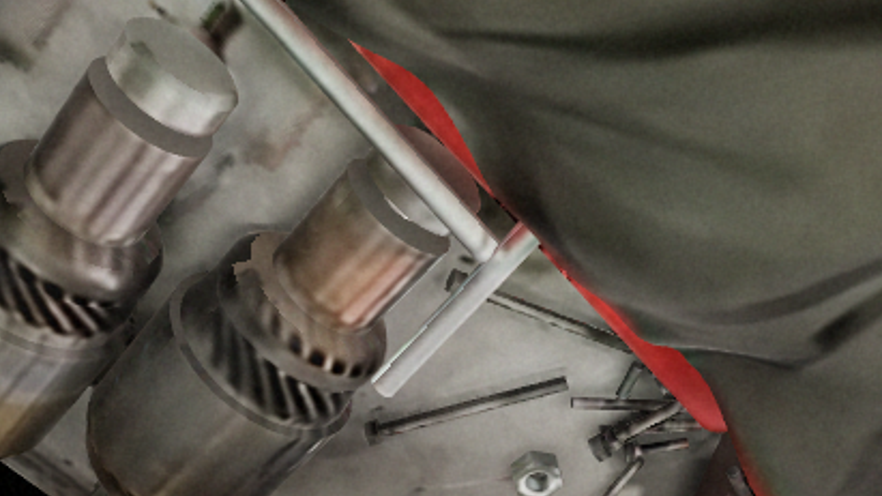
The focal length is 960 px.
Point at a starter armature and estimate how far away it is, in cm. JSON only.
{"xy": [269, 323], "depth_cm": 22.9}
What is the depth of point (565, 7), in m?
0.071
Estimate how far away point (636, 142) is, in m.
0.092
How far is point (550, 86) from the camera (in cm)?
8.7
